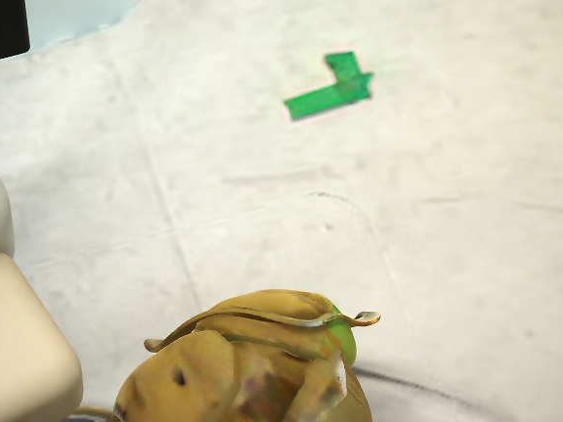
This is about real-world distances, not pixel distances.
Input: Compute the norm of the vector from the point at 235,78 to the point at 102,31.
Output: 0.12 meters
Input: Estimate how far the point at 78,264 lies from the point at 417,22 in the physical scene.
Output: 0.37 meters
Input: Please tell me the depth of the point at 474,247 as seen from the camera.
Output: 2.40 meters
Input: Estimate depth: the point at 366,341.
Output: 2.36 meters
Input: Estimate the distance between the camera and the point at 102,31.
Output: 2.52 meters
